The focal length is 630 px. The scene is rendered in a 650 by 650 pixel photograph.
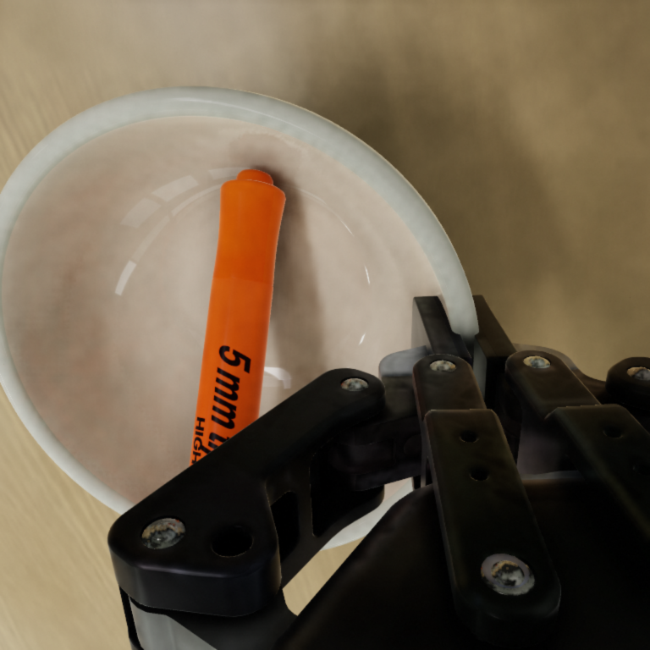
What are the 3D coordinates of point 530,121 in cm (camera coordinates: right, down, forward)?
(6.8, -6.8, 21.0)

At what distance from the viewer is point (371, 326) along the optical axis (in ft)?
0.670

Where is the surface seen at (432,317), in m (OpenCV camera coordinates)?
(0.026, -0.002, 0.154)

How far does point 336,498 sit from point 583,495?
49 millimetres

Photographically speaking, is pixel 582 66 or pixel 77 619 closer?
pixel 582 66

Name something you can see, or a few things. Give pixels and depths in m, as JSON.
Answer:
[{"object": "orange marker", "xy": [233, 397], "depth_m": 0.172}]

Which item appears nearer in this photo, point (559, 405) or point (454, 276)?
point (559, 405)

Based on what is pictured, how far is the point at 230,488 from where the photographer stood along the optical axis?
9.4cm

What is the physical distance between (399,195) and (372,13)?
0.332 ft

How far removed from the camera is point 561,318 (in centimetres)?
23.6

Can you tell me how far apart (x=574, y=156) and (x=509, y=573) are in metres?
0.176

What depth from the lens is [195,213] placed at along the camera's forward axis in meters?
0.201

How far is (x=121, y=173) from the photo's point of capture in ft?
0.579

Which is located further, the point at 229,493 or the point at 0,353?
the point at 0,353

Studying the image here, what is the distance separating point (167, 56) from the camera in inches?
8.62

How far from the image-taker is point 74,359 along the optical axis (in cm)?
19.5

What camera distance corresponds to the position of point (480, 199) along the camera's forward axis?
0.223 m
